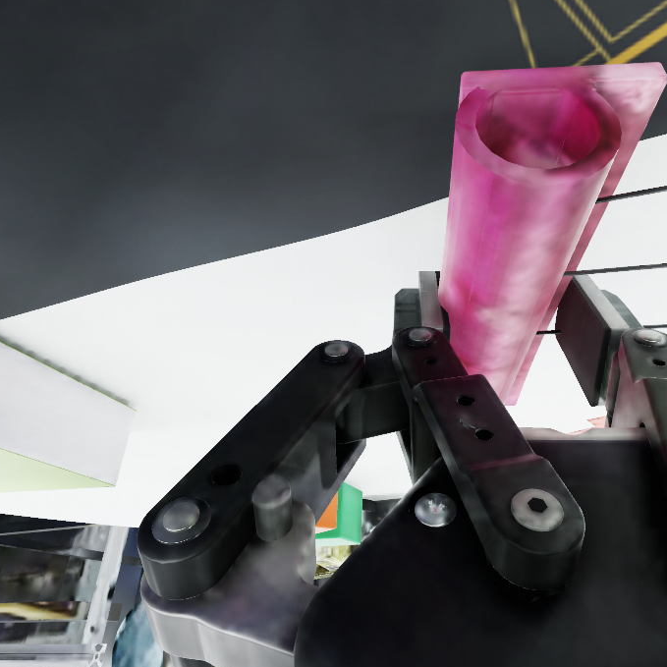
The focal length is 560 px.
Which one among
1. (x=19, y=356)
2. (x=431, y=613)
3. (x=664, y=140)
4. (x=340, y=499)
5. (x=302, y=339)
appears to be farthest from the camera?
(x=340, y=499)

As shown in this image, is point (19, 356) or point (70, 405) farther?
point (70, 405)

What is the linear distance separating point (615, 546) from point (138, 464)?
0.488m

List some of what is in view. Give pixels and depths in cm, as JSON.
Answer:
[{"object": "pink tube", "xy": [509, 205], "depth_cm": 9.0}]

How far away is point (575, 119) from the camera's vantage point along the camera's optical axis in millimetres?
95

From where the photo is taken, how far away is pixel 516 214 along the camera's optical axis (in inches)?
3.59

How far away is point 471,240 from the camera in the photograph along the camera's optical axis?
0.105 m

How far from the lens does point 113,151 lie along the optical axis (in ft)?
0.563

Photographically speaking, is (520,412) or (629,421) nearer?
(629,421)

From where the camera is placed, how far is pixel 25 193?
0.631 feet

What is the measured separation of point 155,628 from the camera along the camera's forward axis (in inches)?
3.28

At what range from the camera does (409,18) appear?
12.4cm

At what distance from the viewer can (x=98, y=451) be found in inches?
13.58

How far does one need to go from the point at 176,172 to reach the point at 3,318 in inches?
5.73

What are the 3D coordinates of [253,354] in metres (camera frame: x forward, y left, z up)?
(0.300, 0.040, -0.010)

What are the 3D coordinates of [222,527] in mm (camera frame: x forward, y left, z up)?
(81, 15, -26)

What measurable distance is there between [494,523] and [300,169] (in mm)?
131
